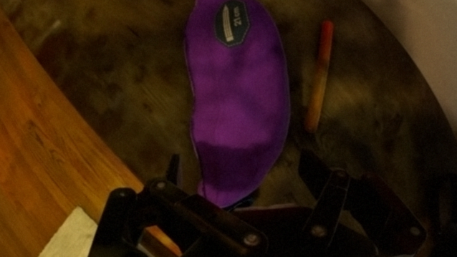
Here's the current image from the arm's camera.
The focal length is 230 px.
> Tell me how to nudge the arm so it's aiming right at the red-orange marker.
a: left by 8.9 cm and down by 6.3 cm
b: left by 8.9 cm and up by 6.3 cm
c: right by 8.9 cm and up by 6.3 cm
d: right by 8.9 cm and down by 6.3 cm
c
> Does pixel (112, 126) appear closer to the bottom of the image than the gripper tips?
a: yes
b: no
b
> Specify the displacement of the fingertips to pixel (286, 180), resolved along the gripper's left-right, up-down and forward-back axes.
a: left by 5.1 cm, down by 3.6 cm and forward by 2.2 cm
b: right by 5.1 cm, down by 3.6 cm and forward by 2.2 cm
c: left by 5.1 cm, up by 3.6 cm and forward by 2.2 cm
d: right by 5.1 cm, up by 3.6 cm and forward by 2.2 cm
b
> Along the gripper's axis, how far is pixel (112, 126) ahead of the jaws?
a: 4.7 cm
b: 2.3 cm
a
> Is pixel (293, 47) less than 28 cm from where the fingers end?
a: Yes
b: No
a
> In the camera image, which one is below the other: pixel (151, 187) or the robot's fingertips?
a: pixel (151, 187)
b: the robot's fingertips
a
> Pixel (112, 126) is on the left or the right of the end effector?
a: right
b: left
b
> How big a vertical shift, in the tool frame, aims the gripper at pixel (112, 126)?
up by 0.8 cm
